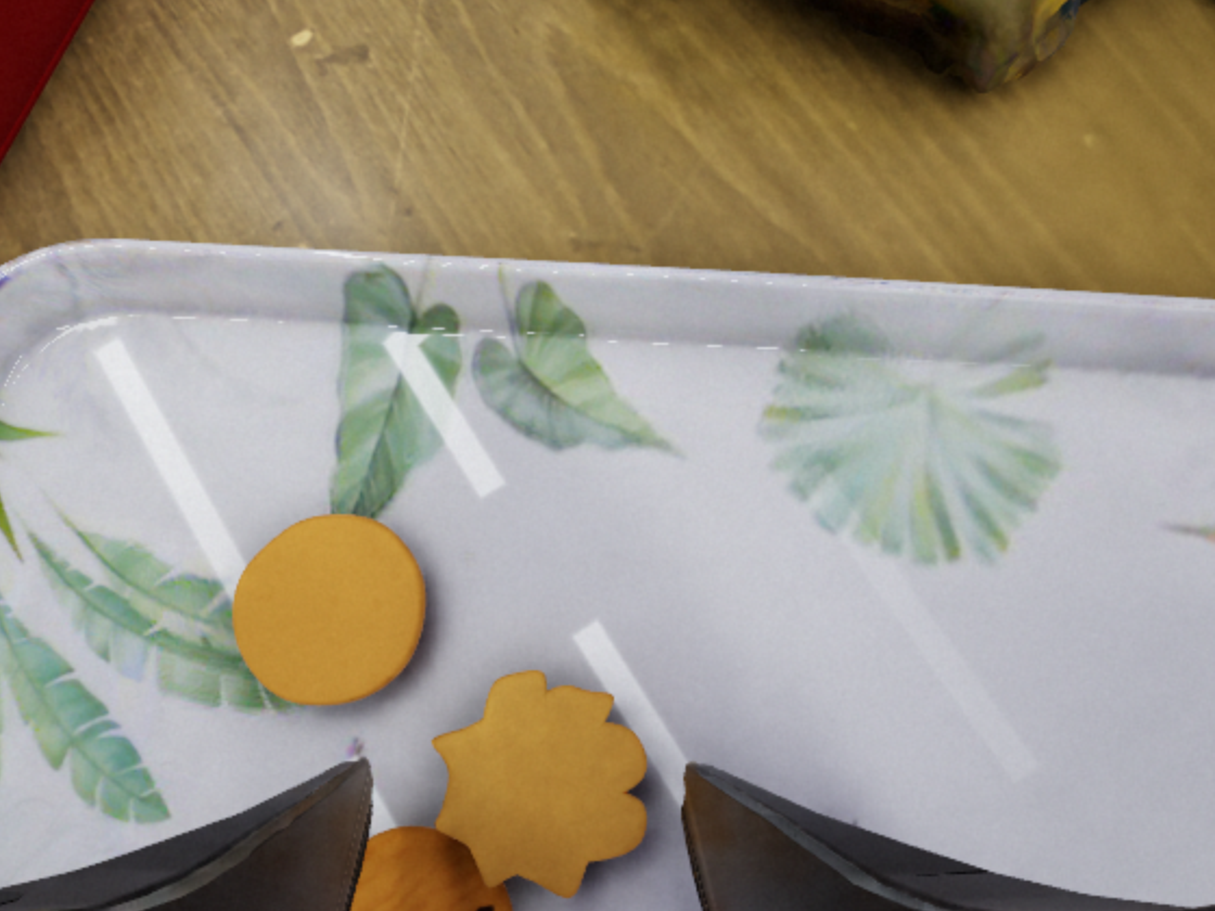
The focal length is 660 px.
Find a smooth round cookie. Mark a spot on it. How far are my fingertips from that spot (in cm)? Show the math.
Where the fingertips would meet: pixel (528, 748), depth ~ 12.0 cm
Smooth round cookie: pixel (313, 580), depth ~ 15.0 cm
Ahead = object depth - fingertip depth = 15.0 - 12.0 = 3.0 cm
Right of the fingertips ~ -4.9 cm
Down from the fingertips ~ -2.7 cm
Straight-line distance = sqrt(ahead**2 + right**2 + down**2) = sqrt(3.0**2 + (-4.9)**2 + (-2.7)**2) = 6.3 cm
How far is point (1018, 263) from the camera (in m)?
0.175
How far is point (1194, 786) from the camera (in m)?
0.148
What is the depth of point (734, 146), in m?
0.182
